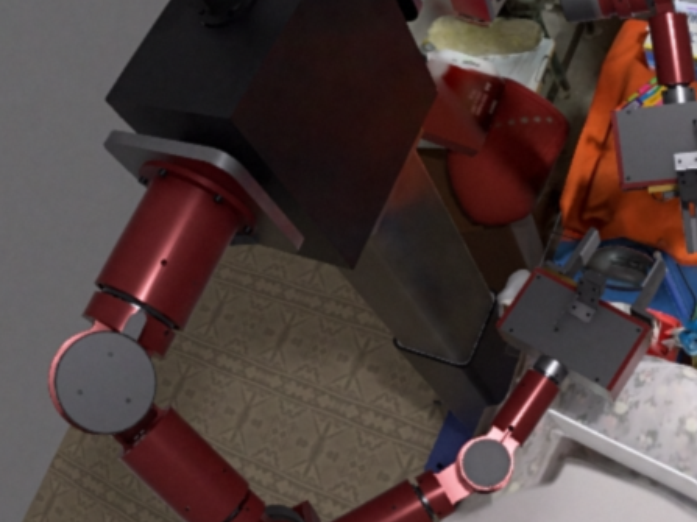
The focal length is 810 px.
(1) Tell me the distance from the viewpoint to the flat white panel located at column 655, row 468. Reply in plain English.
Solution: Close to 86.7 centimeters.
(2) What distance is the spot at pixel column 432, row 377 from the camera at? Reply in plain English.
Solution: The depth is 161.1 centimeters.
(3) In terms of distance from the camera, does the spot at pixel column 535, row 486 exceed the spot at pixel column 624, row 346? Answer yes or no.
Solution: yes
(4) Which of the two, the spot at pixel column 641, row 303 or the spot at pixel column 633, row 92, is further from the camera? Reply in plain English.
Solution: Looks like the spot at pixel column 633, row 92.
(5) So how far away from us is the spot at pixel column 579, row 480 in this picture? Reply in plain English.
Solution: The spot at pixel column 579, row 480 sits about 95.8 centimeters away.
